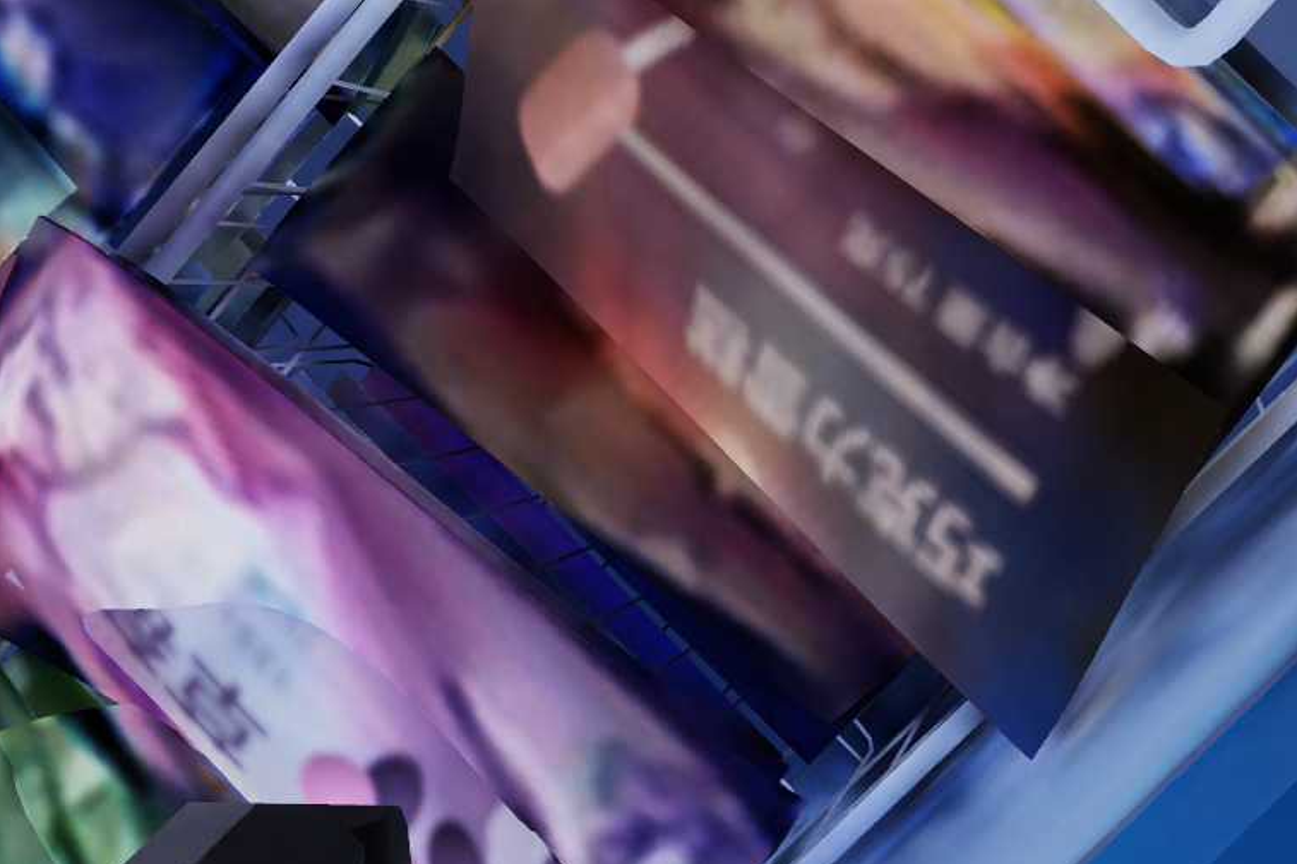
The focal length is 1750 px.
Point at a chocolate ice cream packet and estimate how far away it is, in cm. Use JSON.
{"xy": [1042, 467], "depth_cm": 31.5}
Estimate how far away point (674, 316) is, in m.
0.333
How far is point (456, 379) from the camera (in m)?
0.366
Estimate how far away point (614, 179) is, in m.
0.334
